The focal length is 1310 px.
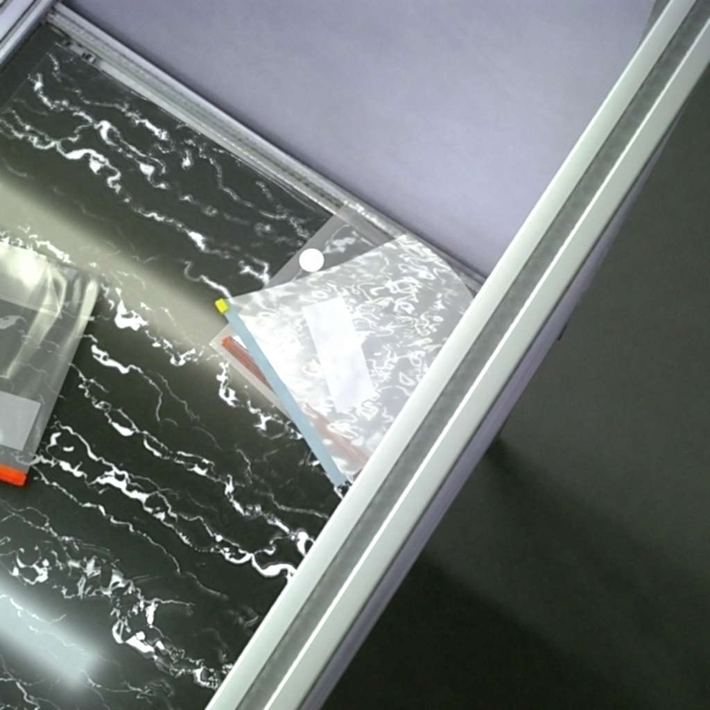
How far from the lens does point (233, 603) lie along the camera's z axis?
4.750 feet

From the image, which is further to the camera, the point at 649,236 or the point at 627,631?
the point at 649,236

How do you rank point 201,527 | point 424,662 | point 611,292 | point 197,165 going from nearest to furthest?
1. point 201,527
2. point 197,165
3. point 424,662
4. point 611,292

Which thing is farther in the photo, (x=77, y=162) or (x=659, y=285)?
(x=659, y=285)

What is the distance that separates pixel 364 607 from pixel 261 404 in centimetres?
98.1

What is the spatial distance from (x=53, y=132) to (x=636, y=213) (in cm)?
116.9

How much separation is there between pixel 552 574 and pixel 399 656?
0.956 ft

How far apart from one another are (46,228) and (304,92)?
0.359 metres

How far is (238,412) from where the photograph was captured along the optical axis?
150.3 centimetres

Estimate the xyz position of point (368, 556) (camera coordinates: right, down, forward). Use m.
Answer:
(0.005, 0.079, 0.517)

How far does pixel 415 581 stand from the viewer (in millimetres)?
2204

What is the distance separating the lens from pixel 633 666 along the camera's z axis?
216.6cm

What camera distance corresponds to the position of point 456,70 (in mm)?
1176

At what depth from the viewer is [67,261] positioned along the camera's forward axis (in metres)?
1.551

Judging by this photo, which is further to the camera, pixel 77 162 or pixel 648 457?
pixel 648 457

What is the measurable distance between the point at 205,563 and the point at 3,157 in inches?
21.71

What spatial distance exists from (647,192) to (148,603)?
1.330m

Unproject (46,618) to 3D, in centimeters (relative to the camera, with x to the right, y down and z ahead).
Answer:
(-33.9, 29.1, 144.5)

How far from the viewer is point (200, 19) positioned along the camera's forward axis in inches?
57.29

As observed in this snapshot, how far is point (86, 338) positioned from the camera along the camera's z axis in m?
1.527

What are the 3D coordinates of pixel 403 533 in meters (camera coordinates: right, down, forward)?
(0.019, 0.071, 0.520)

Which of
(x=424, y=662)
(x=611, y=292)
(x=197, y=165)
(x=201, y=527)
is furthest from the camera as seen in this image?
(x=611, y=292)

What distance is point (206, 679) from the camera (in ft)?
4.682
